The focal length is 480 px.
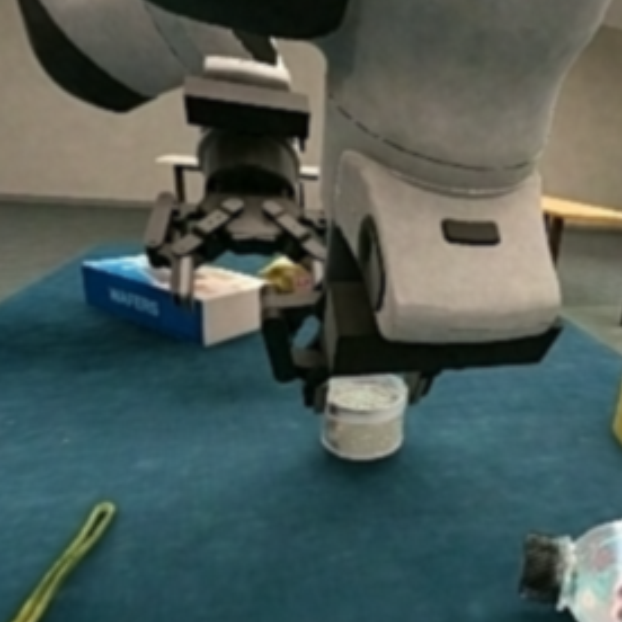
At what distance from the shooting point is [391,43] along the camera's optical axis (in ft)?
0.47

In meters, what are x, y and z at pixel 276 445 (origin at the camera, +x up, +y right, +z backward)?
(-0.102, -0.014, -0.380)

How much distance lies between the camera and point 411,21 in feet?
0.44

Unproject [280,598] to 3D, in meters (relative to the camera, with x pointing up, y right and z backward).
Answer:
(-0.145, -0.008, -0.250)

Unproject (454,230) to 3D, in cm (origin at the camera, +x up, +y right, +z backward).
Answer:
(2.6, 5.1, -15.6)

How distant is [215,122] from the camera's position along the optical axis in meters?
0.43

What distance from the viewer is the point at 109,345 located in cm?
57.5

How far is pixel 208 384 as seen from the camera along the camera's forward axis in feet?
1.58

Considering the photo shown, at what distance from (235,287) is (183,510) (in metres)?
0.31

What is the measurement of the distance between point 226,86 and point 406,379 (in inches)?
10.56

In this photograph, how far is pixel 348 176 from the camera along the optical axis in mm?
175

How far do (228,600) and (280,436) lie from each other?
146 millimetres

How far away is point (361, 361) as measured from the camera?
6.97 inches

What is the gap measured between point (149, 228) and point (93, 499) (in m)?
0.19

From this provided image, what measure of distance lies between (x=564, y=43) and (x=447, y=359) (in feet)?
0.37

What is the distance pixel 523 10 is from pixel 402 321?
0.09 meters

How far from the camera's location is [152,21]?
1.468 feet

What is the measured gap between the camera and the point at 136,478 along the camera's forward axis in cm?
35.6
